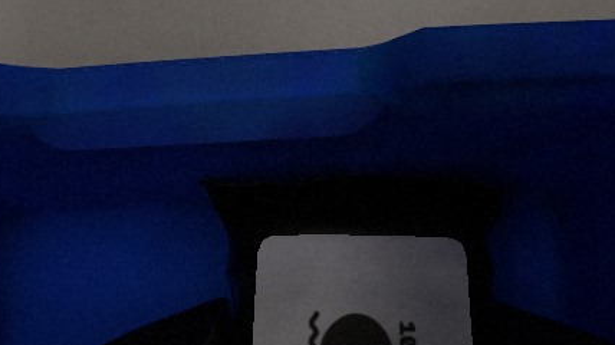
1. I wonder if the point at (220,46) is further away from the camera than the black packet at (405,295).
yes
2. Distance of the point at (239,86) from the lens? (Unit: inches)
4.7 inches
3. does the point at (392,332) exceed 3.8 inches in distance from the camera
yes
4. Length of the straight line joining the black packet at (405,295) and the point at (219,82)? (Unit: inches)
2.7 inches
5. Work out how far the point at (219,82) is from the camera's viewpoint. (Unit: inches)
4.7 inches
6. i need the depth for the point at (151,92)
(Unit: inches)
4.7 inches
